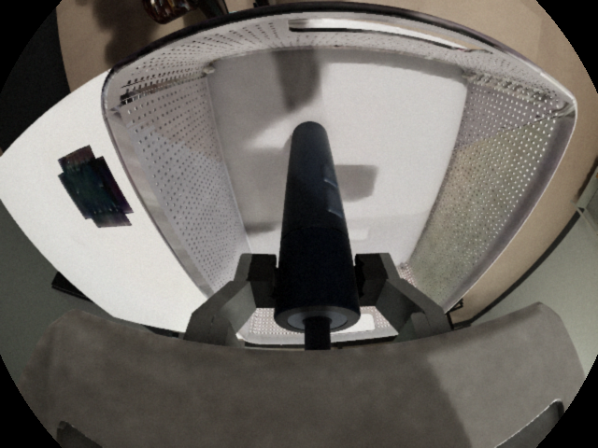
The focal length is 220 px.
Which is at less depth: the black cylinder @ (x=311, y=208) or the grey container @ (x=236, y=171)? The black cylinder sits closer.
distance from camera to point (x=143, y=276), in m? About 0.413 m from the camera.
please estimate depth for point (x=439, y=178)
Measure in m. 0.235 m from the camera.
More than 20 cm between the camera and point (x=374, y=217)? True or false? true
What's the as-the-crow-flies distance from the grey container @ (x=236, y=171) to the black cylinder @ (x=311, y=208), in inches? The distance is about 6.1 in.
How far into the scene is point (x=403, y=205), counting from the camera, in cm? Roughly 26.7 cm.
